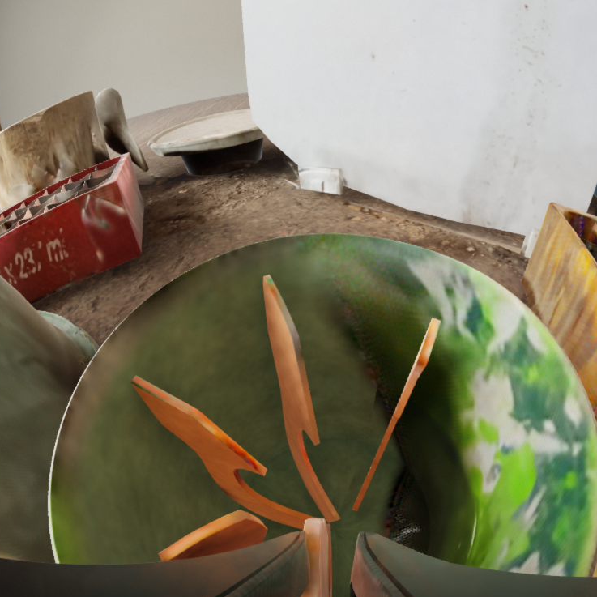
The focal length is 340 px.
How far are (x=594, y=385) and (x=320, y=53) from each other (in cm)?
52.3

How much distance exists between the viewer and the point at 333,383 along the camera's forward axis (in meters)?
0.191

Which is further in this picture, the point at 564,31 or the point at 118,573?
the point at 564,31

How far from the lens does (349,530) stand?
0.614 ft

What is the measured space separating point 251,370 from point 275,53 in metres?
0.514

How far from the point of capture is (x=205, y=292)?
0.127m

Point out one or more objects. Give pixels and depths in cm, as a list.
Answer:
- red crate (69,229): 38.3 cm
- round white lid (180,140): 65.0 cm

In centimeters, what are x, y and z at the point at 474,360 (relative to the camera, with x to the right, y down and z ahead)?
(7.1, 2.4, 12.2)

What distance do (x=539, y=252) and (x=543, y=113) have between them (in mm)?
174

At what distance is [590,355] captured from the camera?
187mm

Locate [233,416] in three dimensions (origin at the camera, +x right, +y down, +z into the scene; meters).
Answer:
(-0.037, 0.064, 0.175)

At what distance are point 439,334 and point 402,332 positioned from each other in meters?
0.019

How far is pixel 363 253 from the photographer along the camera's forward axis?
129 millimetres

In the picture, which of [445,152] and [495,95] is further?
[445,152]

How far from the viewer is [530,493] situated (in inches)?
3.10

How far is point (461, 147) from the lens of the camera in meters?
0.378

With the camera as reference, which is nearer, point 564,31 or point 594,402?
point 594,402

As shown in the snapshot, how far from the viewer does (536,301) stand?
0.987 feet
